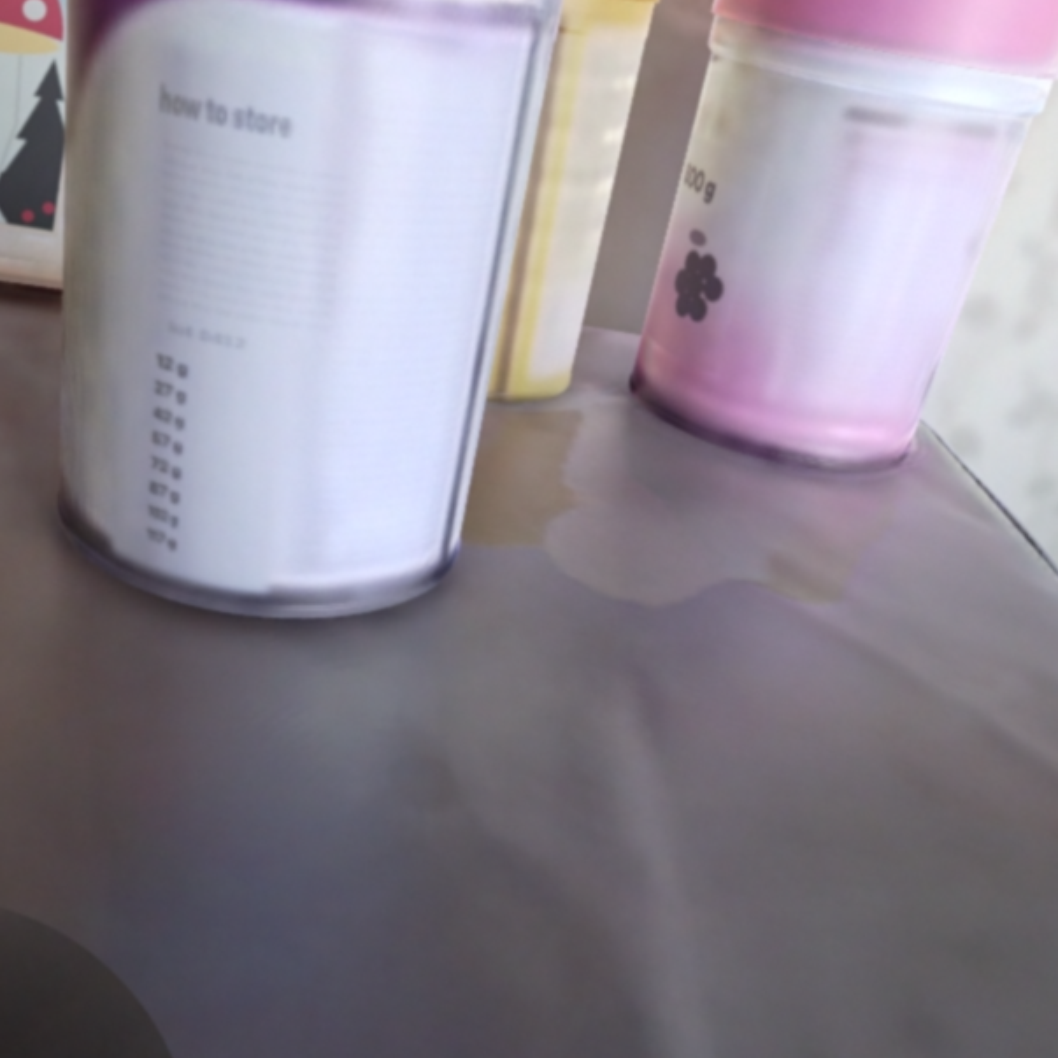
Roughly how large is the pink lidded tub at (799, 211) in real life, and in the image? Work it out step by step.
Actual size ~ 15.5 cm
Opposite edges: (786, 464), (883, 52)
Apparent size = sqrt((883 - 786)**2 + (464 - 52)**2) = 423 px
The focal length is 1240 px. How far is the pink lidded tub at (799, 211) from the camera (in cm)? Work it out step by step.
Distance from the camera = focal length * actual size / apparent size = 1240 * 15.5 / 423 = 45.4 cm
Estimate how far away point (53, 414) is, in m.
0.44
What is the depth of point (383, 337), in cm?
30.9
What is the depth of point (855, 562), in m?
0.44
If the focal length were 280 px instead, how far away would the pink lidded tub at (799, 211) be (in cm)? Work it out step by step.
Distance from the camera = focal length * actual size / apparent size = 280 * 15.5 / 423 = 10.3 cm
